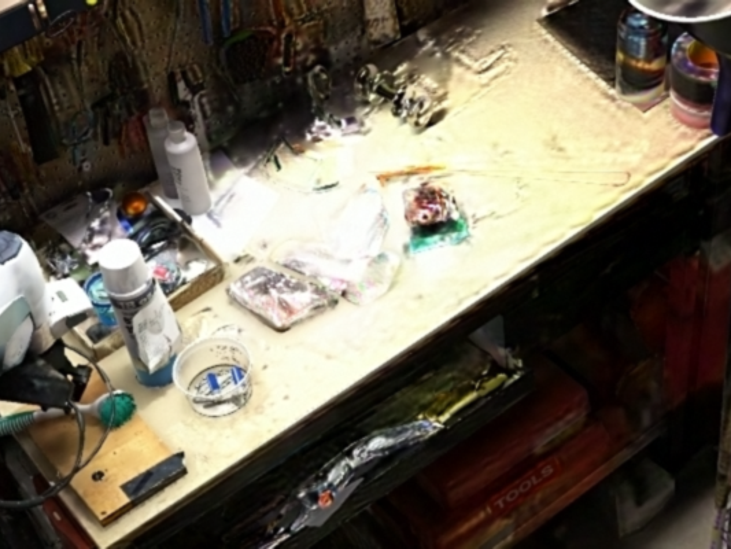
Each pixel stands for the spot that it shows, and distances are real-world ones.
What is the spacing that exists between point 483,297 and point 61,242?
2.277 feet

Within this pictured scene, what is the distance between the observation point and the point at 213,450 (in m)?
1.94

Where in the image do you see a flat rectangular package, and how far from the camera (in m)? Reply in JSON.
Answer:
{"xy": [276, 306], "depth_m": 2.092}

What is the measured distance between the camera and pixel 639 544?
280.4 cm

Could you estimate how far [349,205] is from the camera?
2231 mm

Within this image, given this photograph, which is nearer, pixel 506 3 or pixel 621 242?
pixel 621 242

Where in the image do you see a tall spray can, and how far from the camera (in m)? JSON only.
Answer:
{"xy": [147, 338], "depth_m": 1.950}

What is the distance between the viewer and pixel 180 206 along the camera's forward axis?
7.541 feet

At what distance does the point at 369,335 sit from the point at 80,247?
49.6 centimetres

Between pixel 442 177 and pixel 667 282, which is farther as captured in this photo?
pixel 667 282

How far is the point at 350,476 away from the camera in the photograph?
2.06m

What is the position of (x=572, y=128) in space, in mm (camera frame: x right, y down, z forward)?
(353, -249, 2319)

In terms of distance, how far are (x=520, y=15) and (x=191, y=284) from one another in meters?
0.86

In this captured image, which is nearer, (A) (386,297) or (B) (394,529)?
(A) (386,297)

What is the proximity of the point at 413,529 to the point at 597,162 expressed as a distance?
782 mm

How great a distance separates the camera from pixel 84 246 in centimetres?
218.3

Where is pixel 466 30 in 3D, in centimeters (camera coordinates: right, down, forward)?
(18.9, -45.3, 253.3)

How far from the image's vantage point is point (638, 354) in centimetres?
289.6

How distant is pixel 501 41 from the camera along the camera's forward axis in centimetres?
250.1
